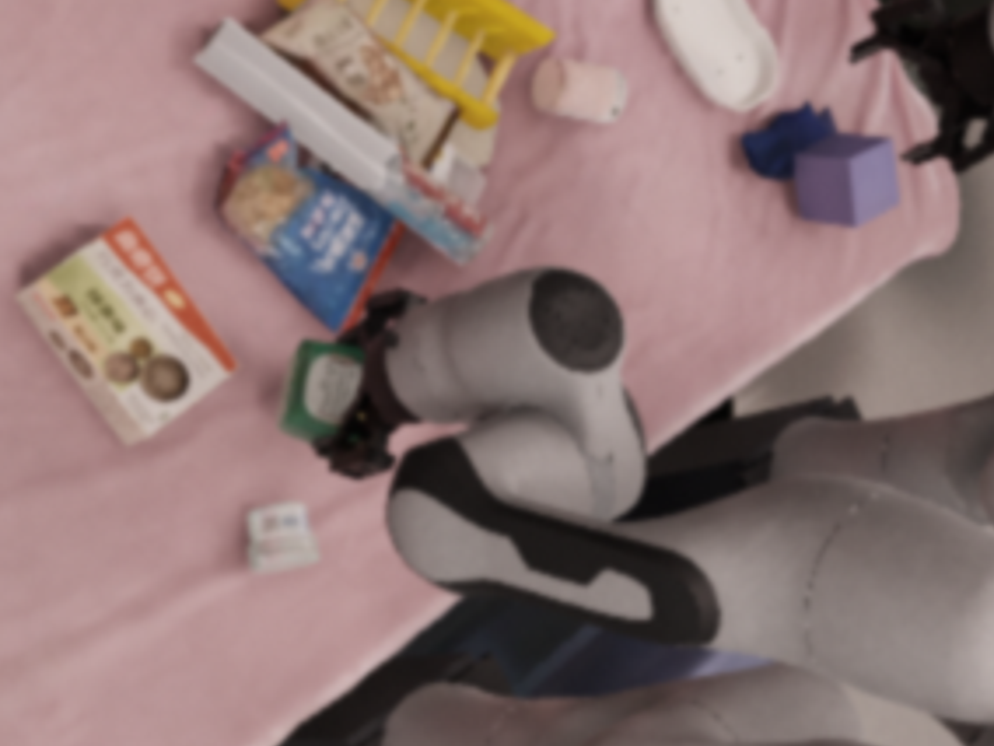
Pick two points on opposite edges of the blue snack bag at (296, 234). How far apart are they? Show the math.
Real span ≈ 10.2 cm
Edge pixels: (267, 269), (342, 182)
Span in the image = √((342 - 267)² + (269 - 182)²) = 115 px
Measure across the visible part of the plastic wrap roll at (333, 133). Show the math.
Real span ≈ 29.0 cm
Edge pixels: (210, 38), (482, 248)
Span in the image = √((482 - 210)² + (248 - 38)²) = 344 px
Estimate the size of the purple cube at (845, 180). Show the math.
Real span ≈ 9.8 cm
Edge pixels: (794, 180), (896, 180)
Span in the image = 896 - 794 = 102 px
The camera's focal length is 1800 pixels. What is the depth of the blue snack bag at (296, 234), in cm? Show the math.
Depth = focal length · real span / span in the image = 1800 · 10.2 / 115 = 159.7 cm
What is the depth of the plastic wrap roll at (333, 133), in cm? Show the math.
Depth = focal length · real span / span in the image = 1800 · 29.0 / 344 = 151.7 cm
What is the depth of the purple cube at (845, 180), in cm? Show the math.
Depth = focal length · real span / span in the image = 1800 · 9.8 / 102 = 172.9 cm
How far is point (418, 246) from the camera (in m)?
1.586
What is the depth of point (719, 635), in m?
1.005
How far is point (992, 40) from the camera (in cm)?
133.0
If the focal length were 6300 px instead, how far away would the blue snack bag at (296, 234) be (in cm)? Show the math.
Depth = focal length · real span / span in the image = 6300 · 10.2 / 115 = 558.8 cm
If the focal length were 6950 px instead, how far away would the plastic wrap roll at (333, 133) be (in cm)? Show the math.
Depth = focal length · real span / span in the image = 6950 · 29.0 / 344 = 585.9 cm
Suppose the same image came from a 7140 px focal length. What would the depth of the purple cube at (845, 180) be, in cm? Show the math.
Depth = focal length · real span / span in the image = 7140 · 9.8 / 102 = 686.0 cm
